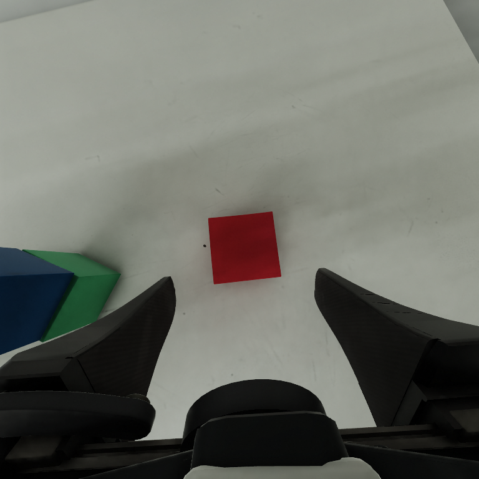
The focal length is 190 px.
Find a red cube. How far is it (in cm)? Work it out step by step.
Pixel: (252, 256)
Endpoints: (210, 251), (276, 244)
Size in the image = √((276 - 210)² + (251 - 244)²) = 66 px
Physical size ≈ 5.0 cm
Distance = focal length · physical size / size in the image = 190 · 5.0 / 66 = 14.4 cm
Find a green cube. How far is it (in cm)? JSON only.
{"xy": [76, 304], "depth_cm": 14.5}
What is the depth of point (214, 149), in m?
0.20
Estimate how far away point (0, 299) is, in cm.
9.7
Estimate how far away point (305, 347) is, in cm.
17.6
